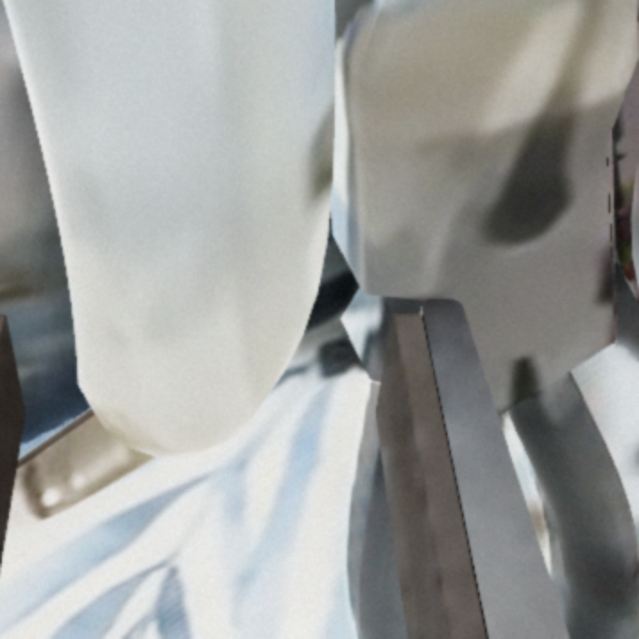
Moving straight along its axis, the tool tip reaches the level of the point at <394, 160> after 0.014 m.
Lining my fingers up with the point at <562, 18> takes a sideways move of 0.038 m to the right.
Along the gripper's pointing direction, the point at <392, 613> lies ahead of the fingertips by 0.008 m.
With the gripper as reference, the point at <392, 613> sits to the right.
The side of the gripper that the point at <394, 160> is on is the right.
Measured along the approach axis, the fingertips are short of the point at <562, 18> by 0.018 m.
